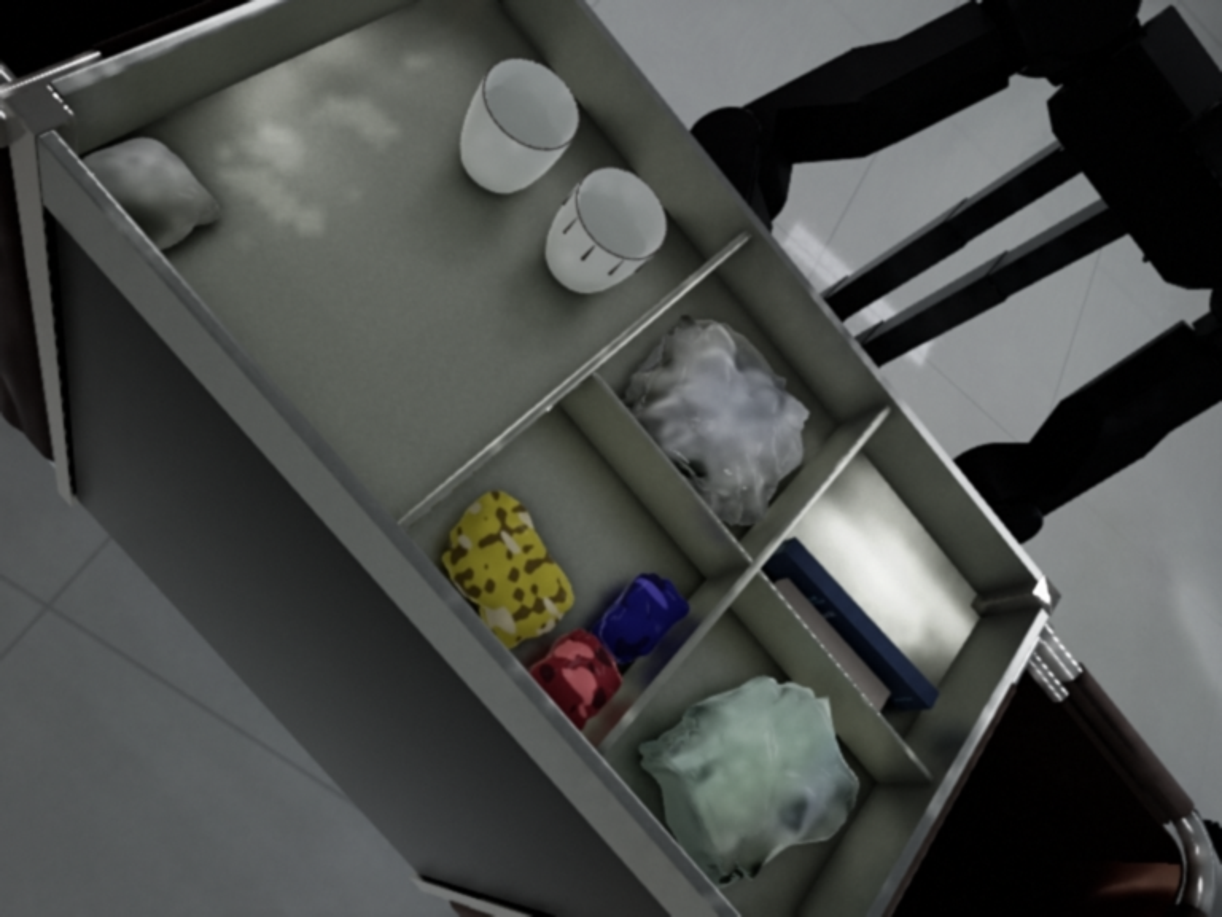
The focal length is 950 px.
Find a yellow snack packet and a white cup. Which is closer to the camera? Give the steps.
Yellow snack packet: pixel (489, 543), depth ≈ 65.4 cm
White cup: pixel (525, 121), depth ≈ 77.6 cm
Compare the depths: 65.4 < 77.6
Closer: yellow snack packet
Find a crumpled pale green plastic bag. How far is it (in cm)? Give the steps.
Pixel: (767, 753)
Edge pixels: (665, 816), (836, 742)
Size in pixels = √((836 − 665)² + (816 − 742)²) = 186 px
True size ≈ 14.3 cm
Distance from the camera = focal length × true size ÷ size in pixels = 950 × 14.3 ÷ 186 = 73.0 cm
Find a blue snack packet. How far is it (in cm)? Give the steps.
Pixel: (661, 608)
Edge pixels: (619, 597), (661, 639)
Size in pixels = √((661 − 619)² + (639 − 597)²) = 59 px
True size ≈ 4.4 cm
Distance from the camera = focal length × true size ÷ size in pixels = 950 × 4.4 ÷ 59 = 70.8 cm
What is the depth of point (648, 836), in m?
0.603
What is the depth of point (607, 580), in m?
0.720
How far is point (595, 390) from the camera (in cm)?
70.1
